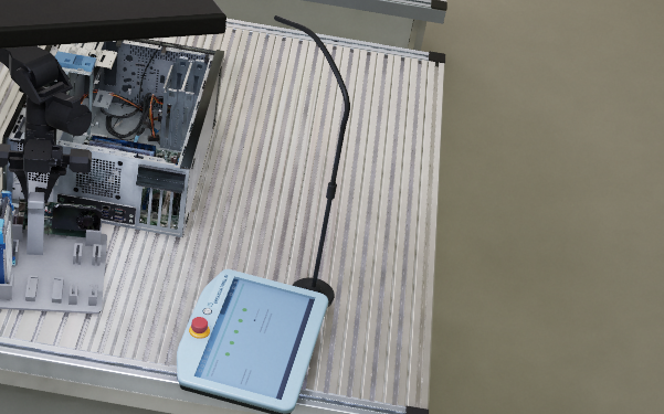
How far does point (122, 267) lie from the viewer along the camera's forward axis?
2689mm

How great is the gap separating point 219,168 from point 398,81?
55.9cm

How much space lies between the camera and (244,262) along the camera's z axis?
275.3 cm

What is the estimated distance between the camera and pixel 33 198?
2.584 metres

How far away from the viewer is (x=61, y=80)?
251.9 centimetres

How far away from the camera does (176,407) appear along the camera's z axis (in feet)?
8.280

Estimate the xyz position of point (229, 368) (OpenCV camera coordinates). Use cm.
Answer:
(-17.9, 28.0, 249.4)

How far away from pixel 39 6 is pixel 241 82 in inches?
55.16

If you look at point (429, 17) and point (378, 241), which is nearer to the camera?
point (378, 241)

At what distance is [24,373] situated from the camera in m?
2.505

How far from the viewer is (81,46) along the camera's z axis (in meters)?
2.958

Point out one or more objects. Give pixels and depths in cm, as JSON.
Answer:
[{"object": "hard drive", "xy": [2, 275], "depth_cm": 254.4}, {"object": "grey parts holder tray", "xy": [61, 273], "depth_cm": 264.3}, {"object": "touchscreen control panel", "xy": [254, 360], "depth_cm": 251.6}]

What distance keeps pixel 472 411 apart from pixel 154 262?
1.232 m

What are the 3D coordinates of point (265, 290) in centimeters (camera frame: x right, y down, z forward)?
(-12.3, 15.5, 265.2)

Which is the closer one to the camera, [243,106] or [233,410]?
[233,410]

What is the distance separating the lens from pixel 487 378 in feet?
12.299

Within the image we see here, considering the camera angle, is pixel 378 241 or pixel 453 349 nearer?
pixel 378 241

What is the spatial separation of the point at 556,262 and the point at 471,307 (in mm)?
351
